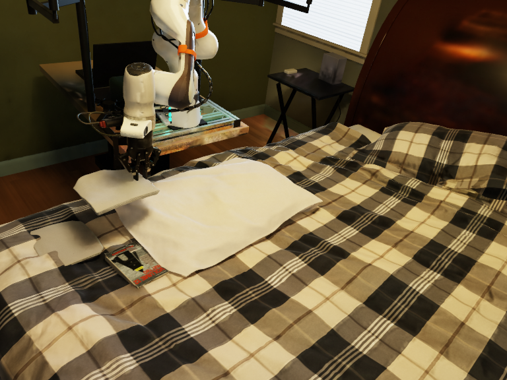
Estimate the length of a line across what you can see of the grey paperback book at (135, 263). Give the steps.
Physical size ≈ 11.2 cm
Opposite edges: (123, 278), (147, 251)
Apparent size = sqrt((147 - 123)^2 + (278 - 251)^2) = 36 px
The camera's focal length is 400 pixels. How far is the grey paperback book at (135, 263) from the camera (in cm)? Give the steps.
Distance from the camera = focal length * physical size / apparent size = 400 * 11.2 / 36 = 124.4 cm
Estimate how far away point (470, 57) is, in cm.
210.7
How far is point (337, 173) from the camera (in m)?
1.833
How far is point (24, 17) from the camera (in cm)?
223.0
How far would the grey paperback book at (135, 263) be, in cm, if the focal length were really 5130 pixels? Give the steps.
Distance from the camera = focal length * physical size / apparent size = 5130 * 11.2 / 36 = 1596.0 cm
